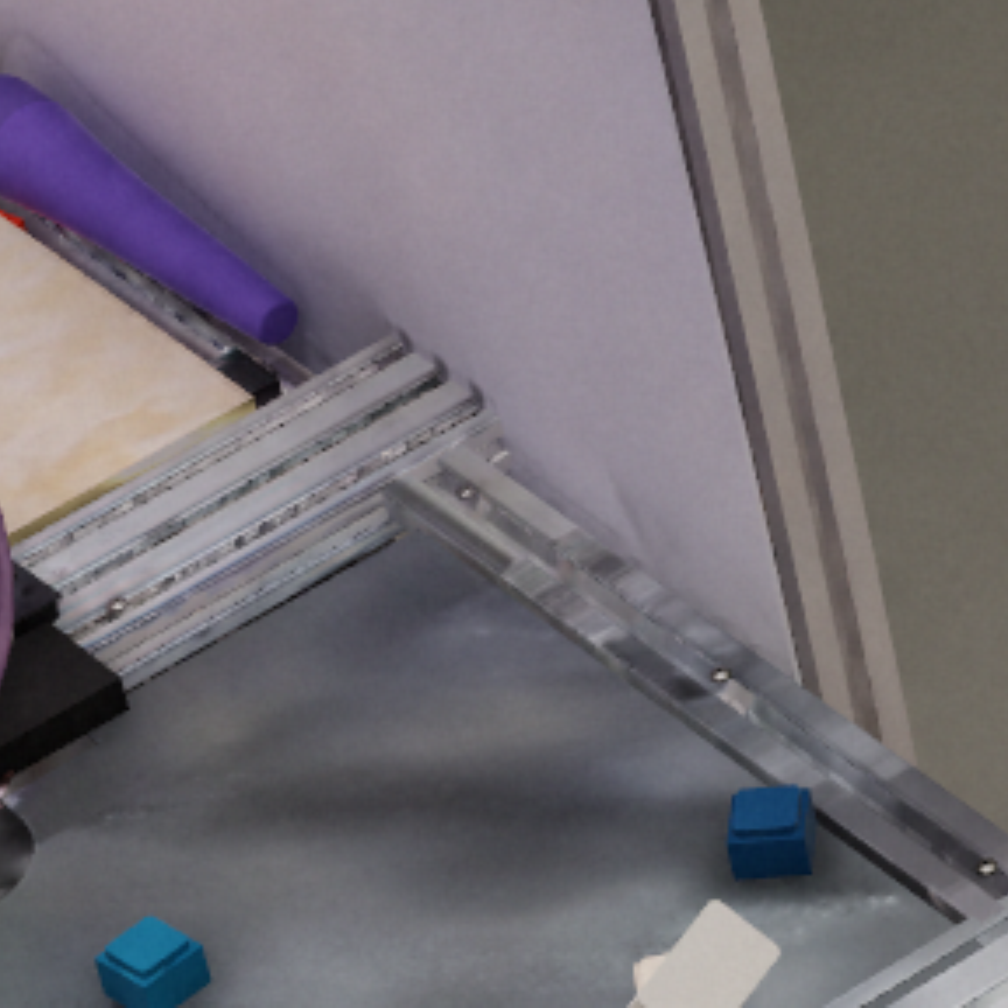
A grasp on the blue toy brick located at (x=757, y=827) requires a jaw opening of about 0.04 m.
Ranking the blue toy brick located at (x=757, y=827) and the purple toy bat by depth, the farther comes out as the purple toy bat.
The real-world distance between the blue block located at (x=138, y=974) and the blue toy brick located at (x=757, y=827) is approximately 0.26 m.
